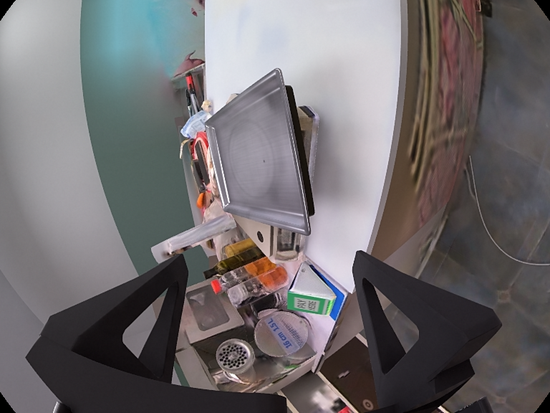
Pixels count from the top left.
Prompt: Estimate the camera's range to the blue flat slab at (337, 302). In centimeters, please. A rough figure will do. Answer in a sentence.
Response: The distance between the lens and the blue flat slab at (337, 302) is 48cm.

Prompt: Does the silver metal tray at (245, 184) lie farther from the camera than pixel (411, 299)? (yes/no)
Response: yes

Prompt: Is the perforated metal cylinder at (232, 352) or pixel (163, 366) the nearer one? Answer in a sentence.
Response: Comparing how far the perforated metal cylinder at (232, 352) and pixel (163, 366) are from the camera, the nearer is pixel (163, 366).

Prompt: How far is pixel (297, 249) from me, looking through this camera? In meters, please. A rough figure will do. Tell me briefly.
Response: Pixel (297, 249) sits 0.52m from the camera.

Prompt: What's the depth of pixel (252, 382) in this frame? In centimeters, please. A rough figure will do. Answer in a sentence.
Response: Relative to the camera, pixel (252, 382) sits at a depth of 55cm.

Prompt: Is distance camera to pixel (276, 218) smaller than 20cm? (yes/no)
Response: no

